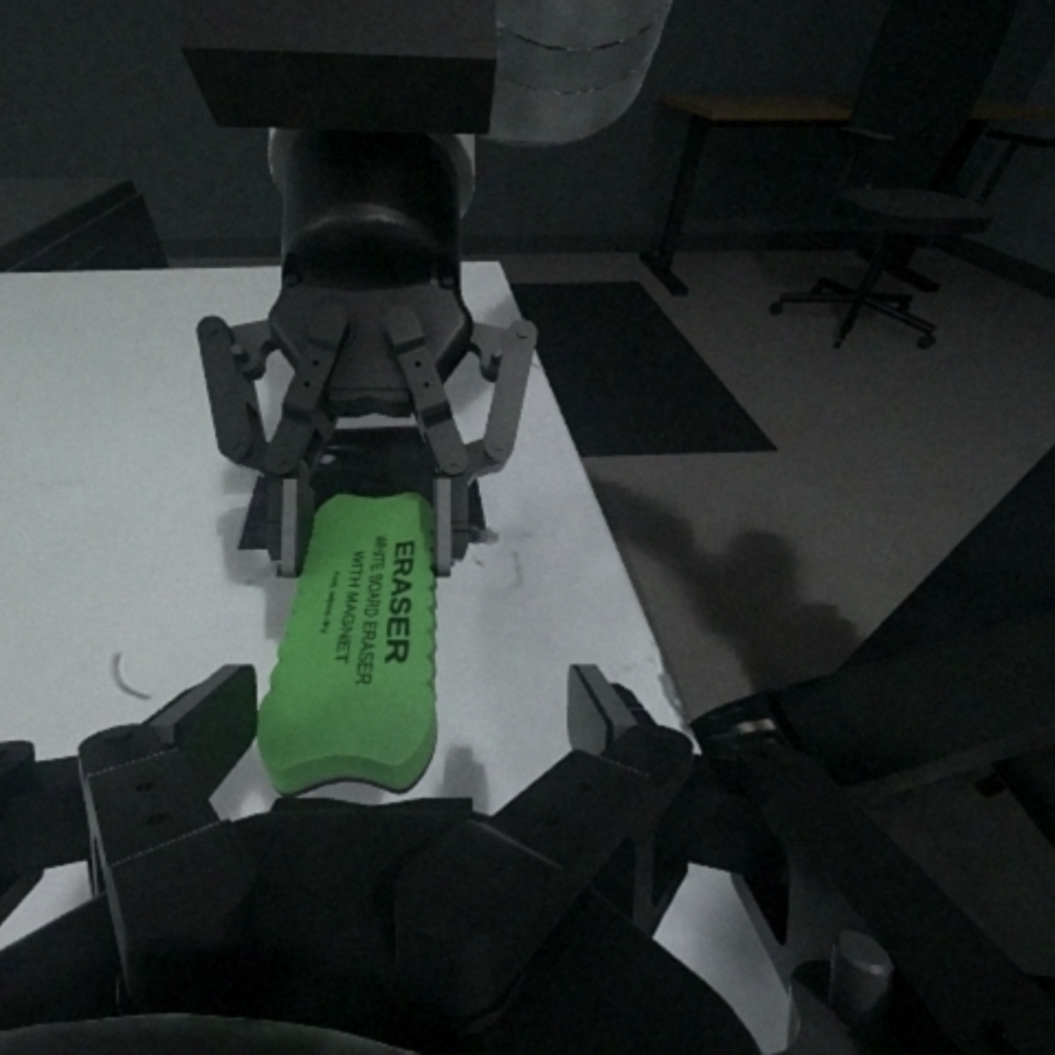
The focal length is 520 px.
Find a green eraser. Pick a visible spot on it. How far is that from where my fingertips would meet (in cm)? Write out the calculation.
Where the fingertips would meet: at (414, 690), depth ≈ 14.8 cm
Green eraser: at (381, 682), depth ≈ 16.3 cm
Forward = object depth - fingertip depth = 16.3 - 14.8 = 1.5 cm
Right of the fingertips ≈ -1.2 cm
Down from the fingertips ≈ 0.3 cm
Distance = √(forward² + right² + down²) = √(1.5² + (-1.2)² + 0.3²) = 1.9 cm
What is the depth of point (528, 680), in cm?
25.5
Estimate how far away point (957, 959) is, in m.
0.05
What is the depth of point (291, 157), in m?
0.20
